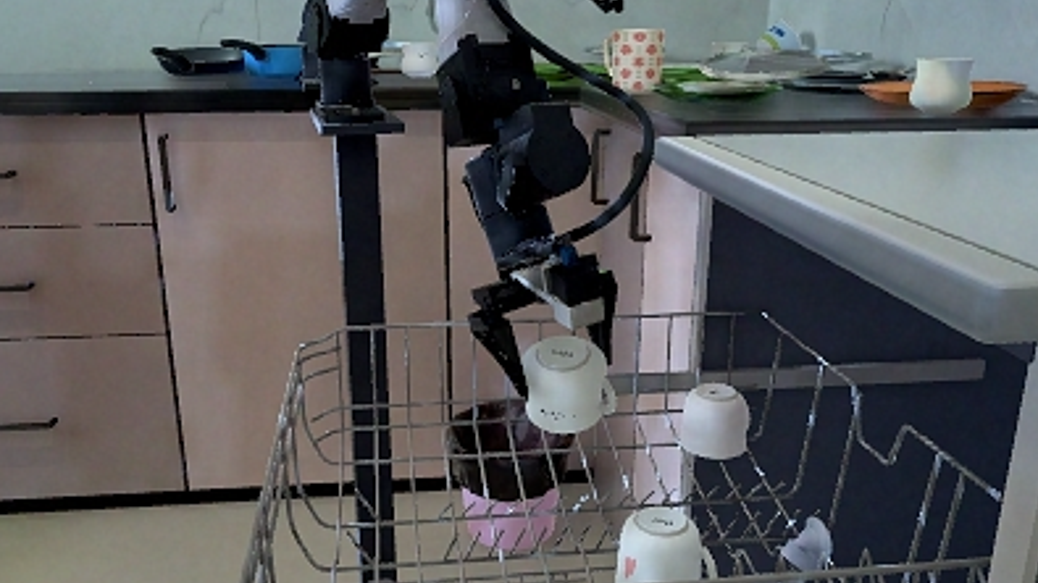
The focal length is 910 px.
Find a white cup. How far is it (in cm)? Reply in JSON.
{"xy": [566, 389], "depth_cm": 75.8}
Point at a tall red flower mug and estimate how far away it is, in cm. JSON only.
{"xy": [637, 77], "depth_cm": 140.1}
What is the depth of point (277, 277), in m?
1.676
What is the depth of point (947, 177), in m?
0.735
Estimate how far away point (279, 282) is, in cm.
168.0
